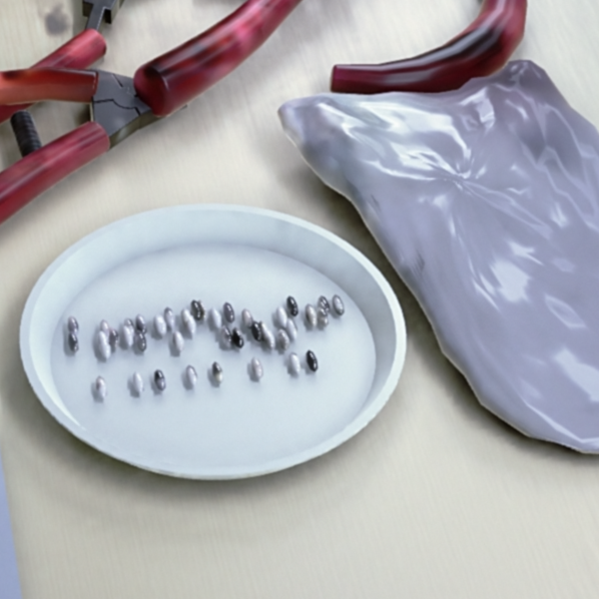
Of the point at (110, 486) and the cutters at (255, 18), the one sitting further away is the cutters at (255, 18).
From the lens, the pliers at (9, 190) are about 83.6 centimeters away.
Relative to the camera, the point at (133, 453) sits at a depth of 76.7 centimeters.
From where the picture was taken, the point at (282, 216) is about 83.2 centimeters away.
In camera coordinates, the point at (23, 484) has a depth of 76.0 centimeters.
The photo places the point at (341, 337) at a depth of 80.6 centimeters.
